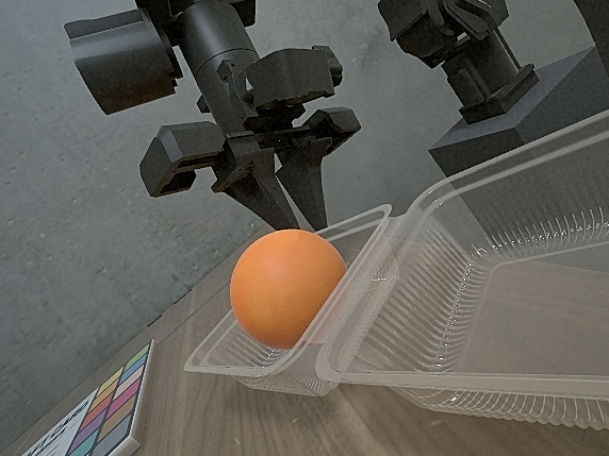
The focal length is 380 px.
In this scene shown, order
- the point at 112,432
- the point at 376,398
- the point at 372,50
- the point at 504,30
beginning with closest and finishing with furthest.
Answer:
the point at 376,398, the point at 112,432, the point at 372,50, the point at 504,30

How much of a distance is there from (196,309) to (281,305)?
442mm

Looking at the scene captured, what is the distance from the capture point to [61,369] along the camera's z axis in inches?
30.87

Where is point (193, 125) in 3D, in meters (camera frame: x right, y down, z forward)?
(-0.071, -0.067, 0.254)

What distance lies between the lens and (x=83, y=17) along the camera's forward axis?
0.750 meters

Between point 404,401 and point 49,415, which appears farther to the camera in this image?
point 49,415

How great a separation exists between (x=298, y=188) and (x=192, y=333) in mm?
287

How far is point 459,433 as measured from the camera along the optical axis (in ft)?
0.436

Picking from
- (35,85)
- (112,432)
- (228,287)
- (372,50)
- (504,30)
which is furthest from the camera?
(504,30)

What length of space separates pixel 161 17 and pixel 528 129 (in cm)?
33.1

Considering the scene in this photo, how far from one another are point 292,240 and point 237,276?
38 mm

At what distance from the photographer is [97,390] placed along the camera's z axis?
1.825 feet

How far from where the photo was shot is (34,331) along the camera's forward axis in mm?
770

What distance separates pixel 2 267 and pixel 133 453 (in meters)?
0.598

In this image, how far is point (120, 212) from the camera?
787 mm

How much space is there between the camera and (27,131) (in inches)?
29.29

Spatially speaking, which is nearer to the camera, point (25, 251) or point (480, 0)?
point (480, 0)

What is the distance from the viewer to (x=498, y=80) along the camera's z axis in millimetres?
369

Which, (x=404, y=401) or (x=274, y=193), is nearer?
(x=404, y=401)

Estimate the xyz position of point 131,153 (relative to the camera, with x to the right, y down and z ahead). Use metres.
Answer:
(-0.336, -0.149, 0.784)

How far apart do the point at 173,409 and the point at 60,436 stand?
239mm

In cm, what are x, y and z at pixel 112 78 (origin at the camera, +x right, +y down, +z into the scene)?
(-13.8, -11.0, 28.8)

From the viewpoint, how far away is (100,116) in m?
0.768
